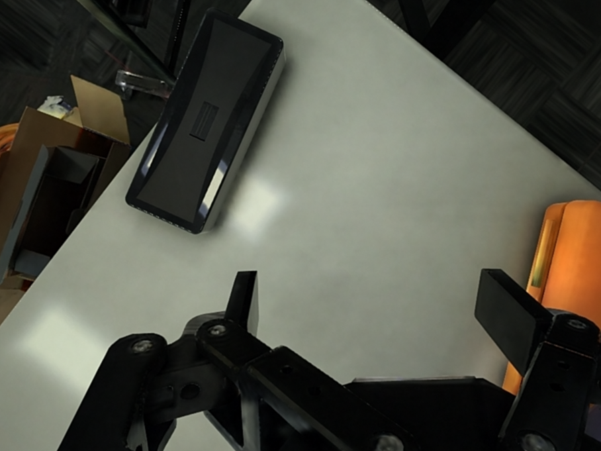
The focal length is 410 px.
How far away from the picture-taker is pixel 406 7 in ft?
4.00

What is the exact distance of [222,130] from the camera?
0.773ft

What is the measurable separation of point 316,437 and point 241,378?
2.5cm

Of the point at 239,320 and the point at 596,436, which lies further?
the point at 596,436

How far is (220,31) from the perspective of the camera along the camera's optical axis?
234 millimetres

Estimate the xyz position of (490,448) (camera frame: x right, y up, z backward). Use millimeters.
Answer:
(36, -42, -76)

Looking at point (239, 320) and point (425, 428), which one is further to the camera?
point (239, 320)

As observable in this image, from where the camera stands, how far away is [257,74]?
0.767 ft

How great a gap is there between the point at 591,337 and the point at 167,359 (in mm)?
111

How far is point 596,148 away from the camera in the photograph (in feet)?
4.30

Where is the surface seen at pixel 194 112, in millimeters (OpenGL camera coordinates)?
(-61, 65, -236)

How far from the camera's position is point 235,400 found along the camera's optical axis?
0.379 ft

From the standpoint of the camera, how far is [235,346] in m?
0.10

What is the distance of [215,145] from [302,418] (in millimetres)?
187

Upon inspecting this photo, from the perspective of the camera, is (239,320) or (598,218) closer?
(239,320)

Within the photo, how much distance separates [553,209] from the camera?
251mm

